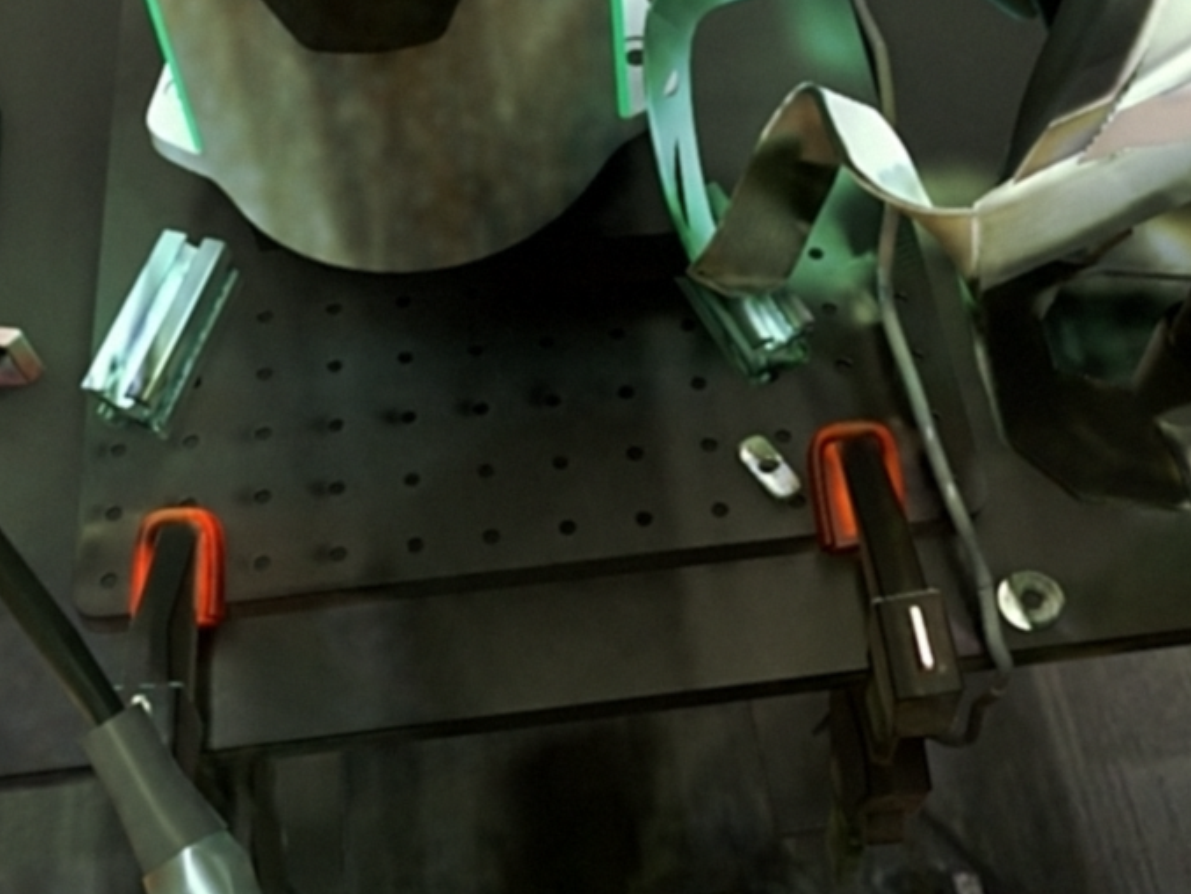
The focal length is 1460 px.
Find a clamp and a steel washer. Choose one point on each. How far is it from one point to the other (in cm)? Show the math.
Clamp: at (847, 511), depth ≈ 47.7 cm
Steel washer: at (1049, 594), depth ≈ 47.5 cm
Difference across the image ≈ 7.1 cm
Depth difference = 47.7 - 47.5 = 0.2 cm
Distance = √(difference across the image² + depth difference²) = √(7.1² + 0.2²) = 7.1 cm
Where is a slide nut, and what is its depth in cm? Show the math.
Pixel: (777, 490)
Edges: (744, 440), (790, 498)
Size in pixels = √((790 - 744)² + (498 - 440)²) = 74 px
Actual size ≈ 2.6 cm
Distance from the camera = focal length · actual size / size in pixels = 1460 · 2.6 / 74 = 51.3 cm
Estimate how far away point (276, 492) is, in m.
0.498
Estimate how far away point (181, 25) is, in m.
0.449
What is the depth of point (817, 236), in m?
0.542
